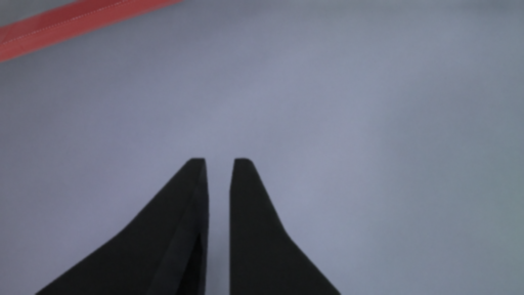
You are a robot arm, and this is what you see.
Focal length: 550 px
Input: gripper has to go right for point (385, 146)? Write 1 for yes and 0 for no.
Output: 1
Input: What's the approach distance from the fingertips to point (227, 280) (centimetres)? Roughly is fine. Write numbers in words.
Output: two centimetres
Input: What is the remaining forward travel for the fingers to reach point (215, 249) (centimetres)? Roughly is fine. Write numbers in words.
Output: three centimetres
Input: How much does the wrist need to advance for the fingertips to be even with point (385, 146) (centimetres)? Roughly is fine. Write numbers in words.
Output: six centimetres
